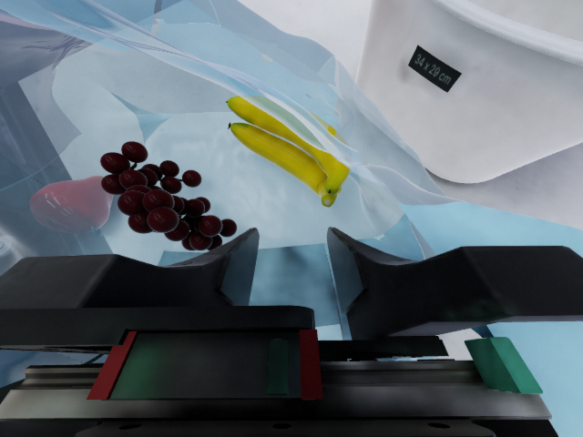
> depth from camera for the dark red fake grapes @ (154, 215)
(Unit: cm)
13.2 cm from the camera.
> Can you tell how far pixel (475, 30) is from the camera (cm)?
Roughly 12.5 cm.
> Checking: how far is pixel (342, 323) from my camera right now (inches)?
Pixel (342, 323) sits about 6.2 in away.
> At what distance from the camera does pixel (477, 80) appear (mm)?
That's 140 mm.
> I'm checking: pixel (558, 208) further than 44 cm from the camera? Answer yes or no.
no
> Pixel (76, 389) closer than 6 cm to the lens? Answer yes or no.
yes
